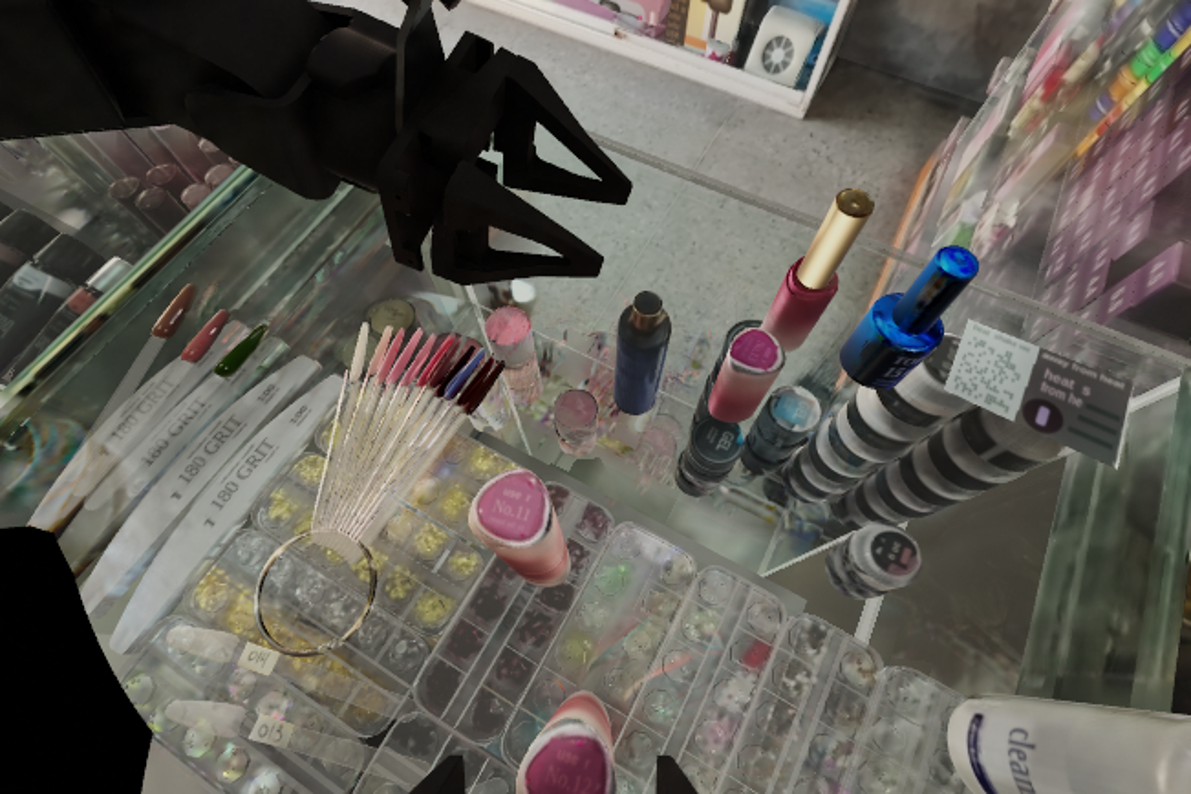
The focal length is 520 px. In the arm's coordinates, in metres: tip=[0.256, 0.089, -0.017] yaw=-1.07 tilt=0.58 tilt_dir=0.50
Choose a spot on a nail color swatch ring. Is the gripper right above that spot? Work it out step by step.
Nail color swatch ring: pixel (368, 493)
Where the gripper would land: (567, 759)
Offset right in the image ≈ -0.102 m
Offset up in the image ≈ 0.096 m
Image right, in the arm's axes = (cos(yaw), sin(yaw)) = (cos(-1.07), sin(-1.07)) = (0.480, -0.877)
Image up, in the arm's axes = (-sin(yaw), cos(yaw)) = (0.877, 0.480)
Move = offset right × image right + offset up × image up = -0.102 × (0.480, -0.877) + 0.096 × (0.877, 0.480) = (0.035, 0.136) m
Goal = tip + move = (0.256, 0.089) + (0.035, 0.136) = (0.291, 0.225) m
Length of the move = √(0.035² + 0.136²) = 0.140 m
Lined up (within 0.02 m)? 0.140 ≥ 0.02, so no
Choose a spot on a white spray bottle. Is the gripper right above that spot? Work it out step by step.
White spray bottle: pixel (1107, 769)
Where the gripper would land: (567, 759)
Offset right in the image ≈ 0.154 m
Offset up in the image ≈ -0.007 m
Image right, in the arm's axes = (cos(yaw), sin(yaw)) = (cos(-1.07), sin(-1.07)) = (0.480, -0.877)
Image up, in the arm's axes = (-sin(yaw), cos(yaw)) = (0.877, 0.480)
Move = offset right × image right + offset up × image up = 0.154 × (0.480, -0.877) + (-0.007) × (0.877, 0.480) = (0.068, -0.138) m
Goal = tip + move = (0.256, 0.089) + (0.068, -0.138) = (0.324, -0.049) m
Length of the move = √(0.068² + (-0.138)²) = 0.154 m
Lined up (within 0.02 m)? 0.154 ≥ 0.02, so no
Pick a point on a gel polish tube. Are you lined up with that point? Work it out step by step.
Gel polish tube: pixel (794, 321)
Where the gripper would land: (567, 759)
Offset right in the image ≈ 0.106 m
Offset up in the image ≈ 0.177 m
Image right, in the arm's axes = (cos(yaw), sin(yaw)) = (cos(-1.07), sin(-1.07)) = (0.480, -0.877)
Image up, in the arm's axes = (-sin(yaw), cos(yaw)) = (0.877, 0.480)
Move = offset right × image right + offset up × image up = 0.106 × (0.480, -0.877) + 0.177 × (0.877, 0.480) = (0.206, -0.008) m
Goal = tip + move = (0.256, 0.089) + (0.206, -0.008) = (0.462, 0.081) m
Length of the move = √(0.206² + (-0.008)²) = 0.206 m
Lined up (within 0.02 m)? 0.206 ≥ 0.02, so no
